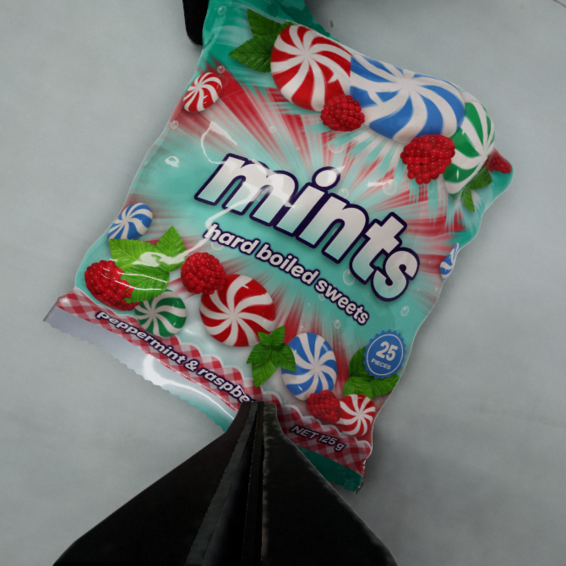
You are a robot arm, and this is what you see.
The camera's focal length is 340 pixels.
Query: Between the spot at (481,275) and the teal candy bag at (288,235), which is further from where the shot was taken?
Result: That's the spot at (481,275).
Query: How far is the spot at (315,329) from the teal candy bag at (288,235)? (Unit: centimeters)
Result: That's roughly 3.9 centimeters.
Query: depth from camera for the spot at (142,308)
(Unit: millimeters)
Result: 117 millimeters.
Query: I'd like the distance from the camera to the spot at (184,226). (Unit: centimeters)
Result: The camera is 11.5 centimeters from the spot at (184,226).
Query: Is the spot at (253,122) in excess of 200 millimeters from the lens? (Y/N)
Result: N
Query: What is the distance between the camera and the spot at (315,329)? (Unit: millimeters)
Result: 132 millimeters or so.
